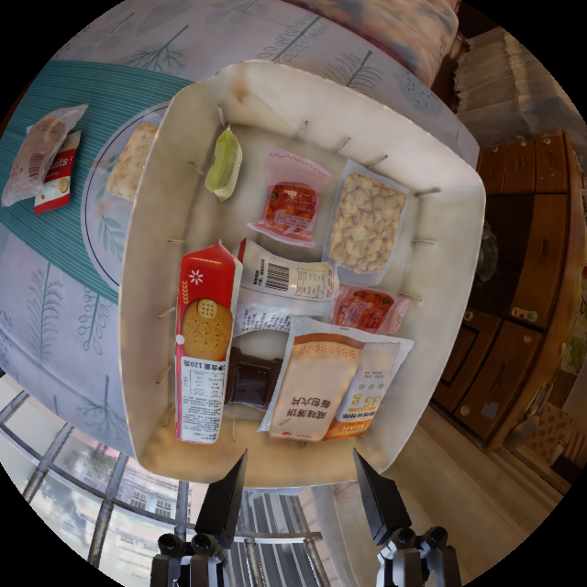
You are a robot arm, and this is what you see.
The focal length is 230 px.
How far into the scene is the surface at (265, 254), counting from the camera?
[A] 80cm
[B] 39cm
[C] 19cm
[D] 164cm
[C] 19cm
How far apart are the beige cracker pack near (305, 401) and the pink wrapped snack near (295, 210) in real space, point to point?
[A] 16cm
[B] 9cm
[A] 16cm
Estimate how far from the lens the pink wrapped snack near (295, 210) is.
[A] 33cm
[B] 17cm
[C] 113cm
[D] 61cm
[B] 17cm
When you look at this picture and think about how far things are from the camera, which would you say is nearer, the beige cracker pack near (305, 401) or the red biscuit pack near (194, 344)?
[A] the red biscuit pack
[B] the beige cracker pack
[A] the red biscuit pack
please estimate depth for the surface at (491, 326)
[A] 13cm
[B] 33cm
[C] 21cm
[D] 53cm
[D] 53cm
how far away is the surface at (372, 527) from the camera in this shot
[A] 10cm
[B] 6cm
[B] 6cm
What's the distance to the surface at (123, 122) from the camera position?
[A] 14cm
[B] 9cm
[A] 14cm
